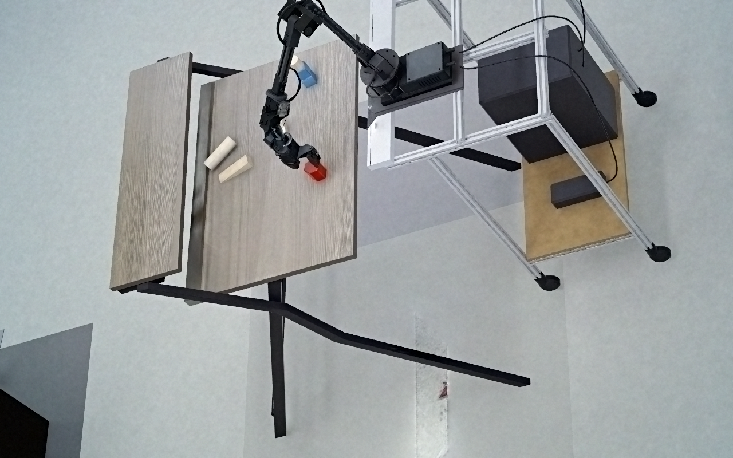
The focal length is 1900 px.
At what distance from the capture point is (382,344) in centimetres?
462.3

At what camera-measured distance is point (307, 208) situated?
4431 millimetres

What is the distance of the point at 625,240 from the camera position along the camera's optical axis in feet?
15.306

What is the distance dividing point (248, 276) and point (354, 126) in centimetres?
43.5

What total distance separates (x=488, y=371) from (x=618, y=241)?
458mm

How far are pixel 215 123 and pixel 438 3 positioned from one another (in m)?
0.629

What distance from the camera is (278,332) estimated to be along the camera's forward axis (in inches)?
181.05

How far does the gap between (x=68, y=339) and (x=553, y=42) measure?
1851 mm

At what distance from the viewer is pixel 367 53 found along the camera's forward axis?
4353mm

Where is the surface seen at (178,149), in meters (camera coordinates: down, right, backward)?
(-0.190, -0.448, -4.546)

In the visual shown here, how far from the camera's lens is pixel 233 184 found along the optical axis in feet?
15.056

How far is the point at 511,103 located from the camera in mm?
4667

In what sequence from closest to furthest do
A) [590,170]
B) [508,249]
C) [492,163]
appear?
[590,170] < [508,249] < [492,163]

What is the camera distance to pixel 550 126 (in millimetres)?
4269

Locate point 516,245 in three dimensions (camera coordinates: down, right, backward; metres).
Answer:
(0.042, 0.371, -4.717)

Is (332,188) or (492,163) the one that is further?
(492,163)

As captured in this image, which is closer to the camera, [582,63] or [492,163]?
[582,63]
